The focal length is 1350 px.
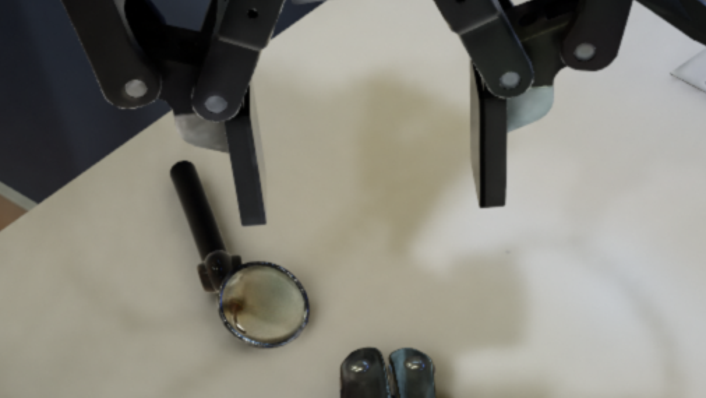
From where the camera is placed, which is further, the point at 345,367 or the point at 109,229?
the point at 109,229

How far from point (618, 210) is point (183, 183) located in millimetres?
165

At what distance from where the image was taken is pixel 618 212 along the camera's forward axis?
1.657 feet

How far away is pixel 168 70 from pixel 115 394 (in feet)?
0.540

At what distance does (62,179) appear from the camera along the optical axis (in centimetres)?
144.4

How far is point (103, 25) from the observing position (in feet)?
1.019

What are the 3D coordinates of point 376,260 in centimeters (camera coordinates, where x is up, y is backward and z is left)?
(-2.2, -49.5, -0.8)

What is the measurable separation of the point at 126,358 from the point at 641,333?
176 millimetres

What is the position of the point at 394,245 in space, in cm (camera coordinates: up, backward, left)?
(-1.7, -50.0, -1.5)

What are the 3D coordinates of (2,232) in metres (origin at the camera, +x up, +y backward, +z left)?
(-0.013, -0.518, 0.133)

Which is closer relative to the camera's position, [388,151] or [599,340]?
[599,340]

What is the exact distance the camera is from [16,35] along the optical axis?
132.8 cm

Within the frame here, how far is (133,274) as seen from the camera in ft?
1.631

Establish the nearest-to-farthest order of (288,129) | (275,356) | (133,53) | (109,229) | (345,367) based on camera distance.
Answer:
(133,53) → (345,367) → (275,356) → (109,229) → (288,129)

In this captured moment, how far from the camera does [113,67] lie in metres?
0.318

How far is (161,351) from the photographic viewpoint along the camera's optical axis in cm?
46.9

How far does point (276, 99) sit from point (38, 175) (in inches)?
37.74

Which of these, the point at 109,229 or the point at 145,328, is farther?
the point at 109,229

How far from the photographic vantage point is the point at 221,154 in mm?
545

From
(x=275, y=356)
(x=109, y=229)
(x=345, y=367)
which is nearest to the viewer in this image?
(x=345, y=367)

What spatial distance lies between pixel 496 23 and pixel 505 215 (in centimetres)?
20.0

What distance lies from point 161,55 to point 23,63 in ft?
3.508

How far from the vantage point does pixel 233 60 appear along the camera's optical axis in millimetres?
319
